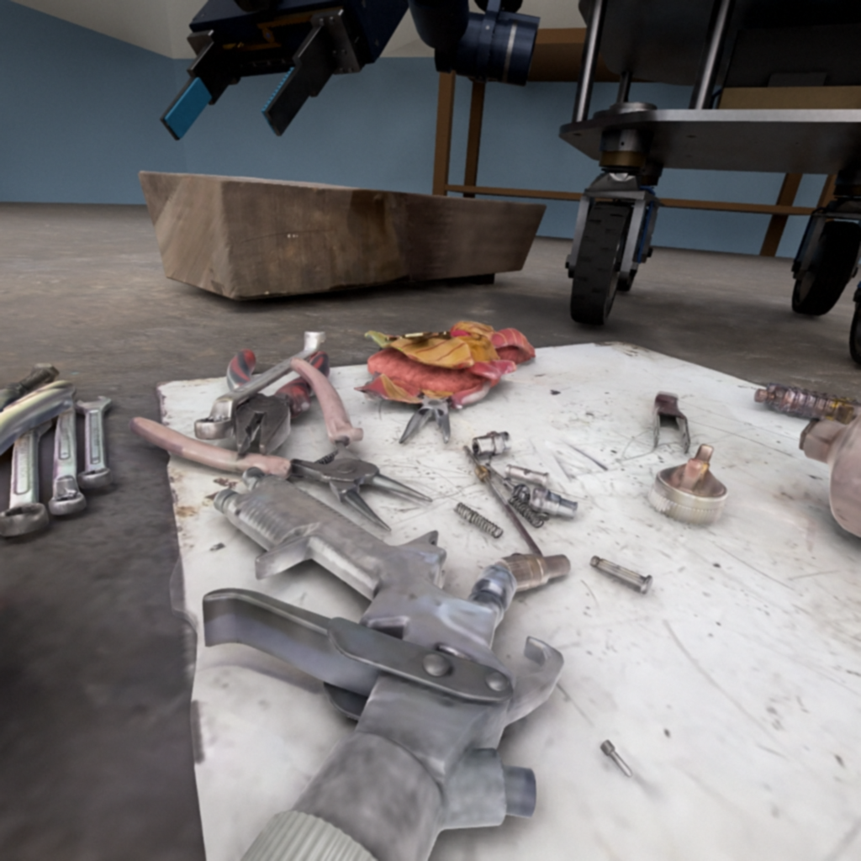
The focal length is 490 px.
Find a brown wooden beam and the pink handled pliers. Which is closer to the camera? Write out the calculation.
Brown wooden beam: pixel (200, 240), depth ≈ 63.6 cm
Pink handled pliers: pixel (343, 476), depth ≈ 26.2 cm
Depths: 26.2 < 63.6
Answer: pink handled pliers
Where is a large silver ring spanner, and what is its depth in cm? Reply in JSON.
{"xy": [209, 430], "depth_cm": 27.7}
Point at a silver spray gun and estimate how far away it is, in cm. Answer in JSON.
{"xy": [443, 701], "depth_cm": 13.0}
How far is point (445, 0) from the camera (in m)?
0.56
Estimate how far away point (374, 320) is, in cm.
65.7
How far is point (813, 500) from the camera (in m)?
0.29
